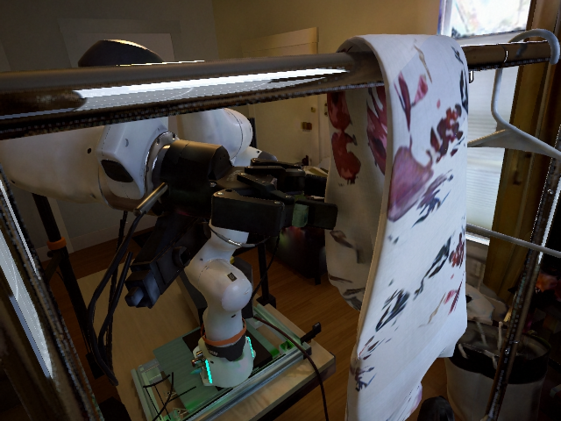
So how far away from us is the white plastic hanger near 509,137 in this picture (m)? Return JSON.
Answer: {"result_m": 0.389}
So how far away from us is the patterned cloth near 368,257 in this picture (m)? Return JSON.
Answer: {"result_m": 0.326}
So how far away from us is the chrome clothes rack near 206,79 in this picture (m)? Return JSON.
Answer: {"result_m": 0.149}
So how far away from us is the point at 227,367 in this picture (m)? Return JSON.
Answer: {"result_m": 0.989}
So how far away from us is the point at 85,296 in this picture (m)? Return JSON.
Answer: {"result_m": 1.571}
